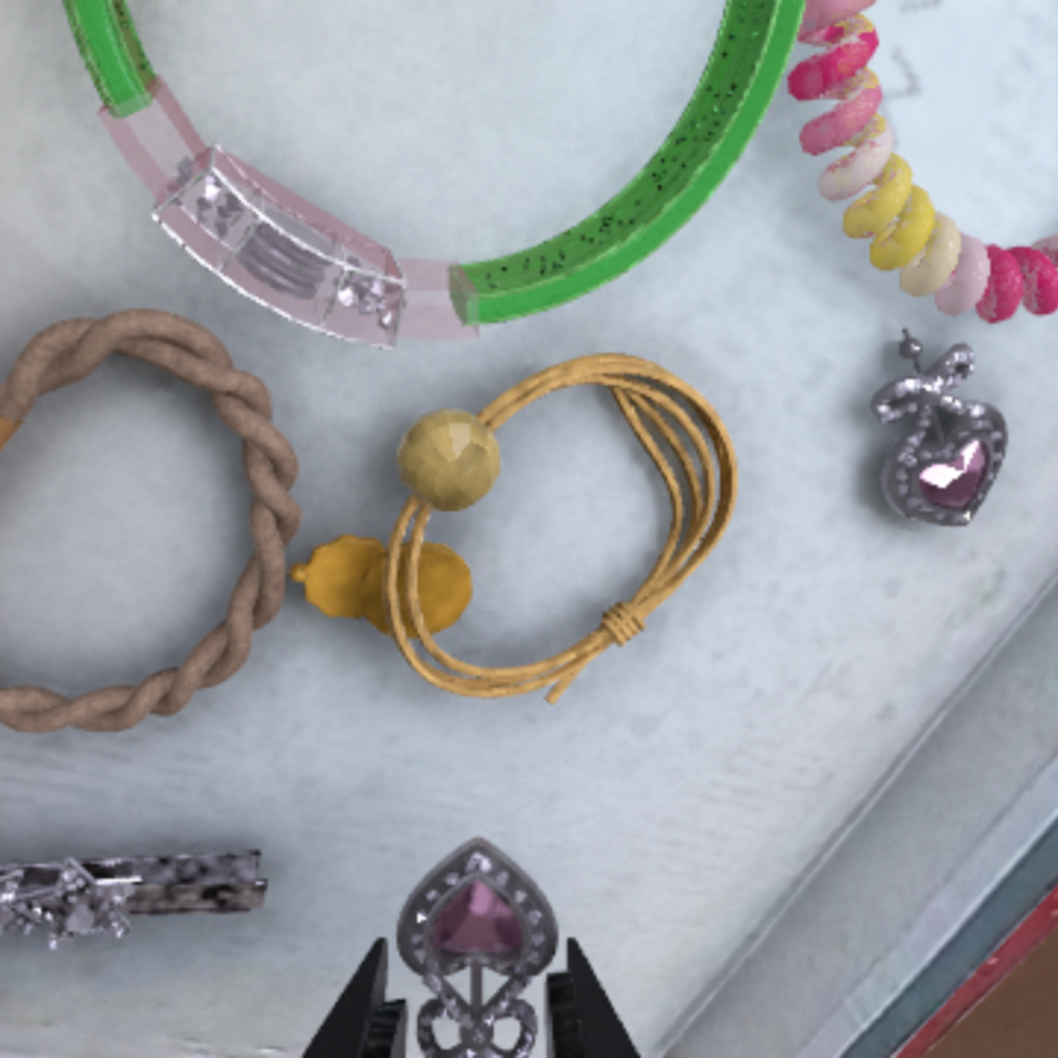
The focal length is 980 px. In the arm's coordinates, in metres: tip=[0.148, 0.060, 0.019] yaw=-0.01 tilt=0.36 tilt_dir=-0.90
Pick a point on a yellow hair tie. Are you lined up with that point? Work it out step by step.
Yellow hair tie: pixel (433, 465)
Spot straight below the gripper: (426, 743)
Error right in the picture ≈ 0.001 m
Error up in the picture ≈ 0.060 m
Picture right, in the arm's axes = (cos(yaw), sin(yaw)) = (cos(-0.01), sin(-0.01)) = (1.000, -0.010)
Picture up, in the arm's axes = (-sin(yaw), cos(yaw)) = (0.010, 1.000)
Move = error right * picture right + error up * picture up = 0.001 * (1.000, -0.010) + 0.060 * (0.010, 1.000) = (0.002, 0.060) m
Goal = tip + move = (0.148, 0.060) + (0.002, 0.060) = (0.150, 0.120) m
Length of the move = sqrt(0.002^2 + 0.060^2) = 0.060 m
Lined up (within 0.02 m)? 0.060 >= 0.02, so no
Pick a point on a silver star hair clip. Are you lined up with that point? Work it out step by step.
Silver star hair clip: pixel (51, 891)
Spot straight below the gripper: (426, 743)
Error right in the picture ≈ -0.060 m
Error up in the picture ≈ -0.010 m
Picture right, in the arm's axes = (cos(yaw), sin(yaw)) = (cos(-0.01), sin(-0.01)) = (1.000, -0.010)
Picture up, in the arm's axes = (-sin(yaw), cos(yaw)) = (0.010, 1.000)
Move = error right * picture right + error up * picture up = -0.060 * (1.000, -0.010) + (-0.010) * (0.010, 1.000) = (-0.060, -0.009) m
Goal = tip + move = (0.148, 0.060) + (-0.060, -0.009) = (0.088, 0.051) m
Length of the move = sqrt((-0.060)^2 + (-0.009)^2) = 0.061 m
Lined up (within 0.02 m)? 0.061 >= 0.02, so no
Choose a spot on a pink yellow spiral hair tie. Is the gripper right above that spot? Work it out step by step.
Pink yellow spiral hair tie: pixel (956, 274)
Spot straight below the gripper: (426, 743)
Error right in the picture ≈ 0.073 m
Error up in the picture ≈ 0.077 m
Picture right, in the arm's axes = (cos(yaw), sin(yaw)) = (cos(-0.01), sin(-0.01)) = (1.000, -0.010)
Picture up, in the arm's axes = (-sin(yaw), cos(yaw)) = (0.010, 1.000)
Move = error right * picture right + error up * picture up = 0.073 * (1.000, -0.010) + 0.077 * (0.010, 1.000) = (0.074, 0.076) m
Goal = tip + move = (0.148, 0.060) + (0.074, 0.076) = (0.222, 0.136) m
Length of the move = sqrt(0.074^2 + 0.076^2) = 0.106 m
Lined up (within 0.02 m)? 0.106 >= 0.02, so no
